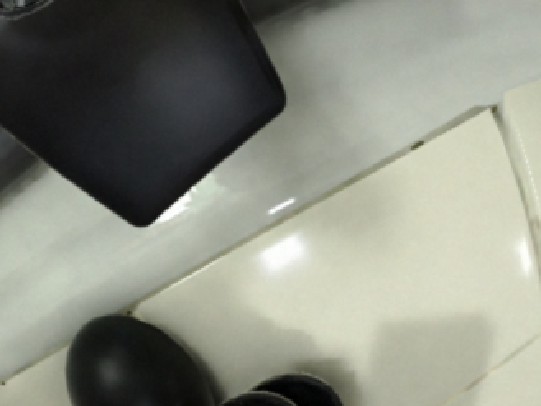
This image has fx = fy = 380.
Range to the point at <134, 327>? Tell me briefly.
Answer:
Depth: 85 mm.
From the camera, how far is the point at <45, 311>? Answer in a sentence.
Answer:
It's roughly 92 mm from the lens.
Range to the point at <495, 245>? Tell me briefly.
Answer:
Looks like 97 mm.
